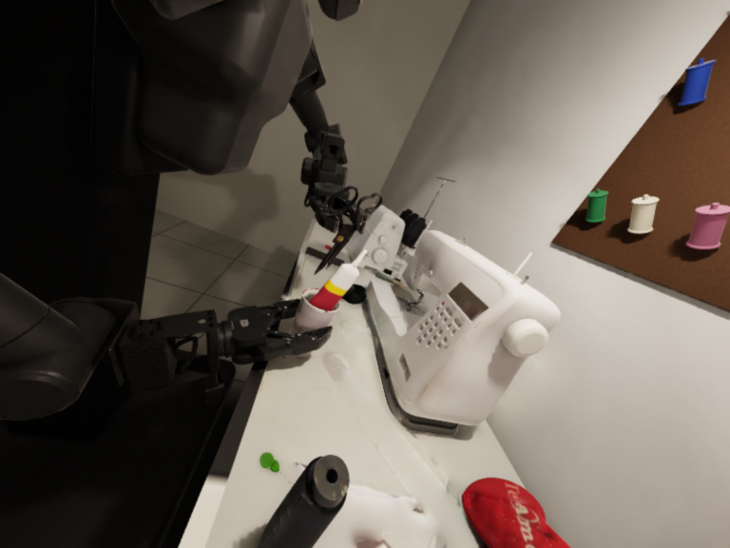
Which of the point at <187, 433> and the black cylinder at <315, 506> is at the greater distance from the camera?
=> point at <187, 433>
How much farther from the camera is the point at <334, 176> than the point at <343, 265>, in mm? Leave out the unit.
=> 160
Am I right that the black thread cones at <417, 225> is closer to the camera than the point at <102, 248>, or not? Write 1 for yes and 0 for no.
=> 0
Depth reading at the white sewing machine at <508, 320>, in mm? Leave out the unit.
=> 368
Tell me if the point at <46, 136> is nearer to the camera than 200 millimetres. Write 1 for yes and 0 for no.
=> 0
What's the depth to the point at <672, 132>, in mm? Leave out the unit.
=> 434
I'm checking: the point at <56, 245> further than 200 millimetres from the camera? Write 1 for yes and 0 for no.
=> 1
